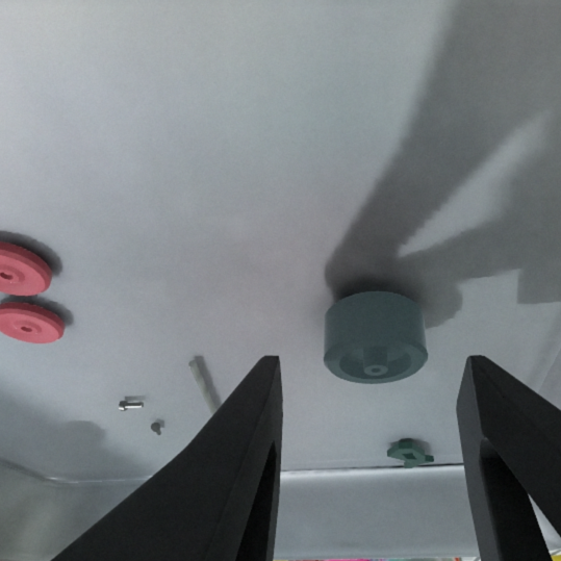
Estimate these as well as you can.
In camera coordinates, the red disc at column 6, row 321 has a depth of 10 cm.
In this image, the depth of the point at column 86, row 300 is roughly 10 cm.
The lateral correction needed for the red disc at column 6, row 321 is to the left.
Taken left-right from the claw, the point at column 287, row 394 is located 2 cm left.
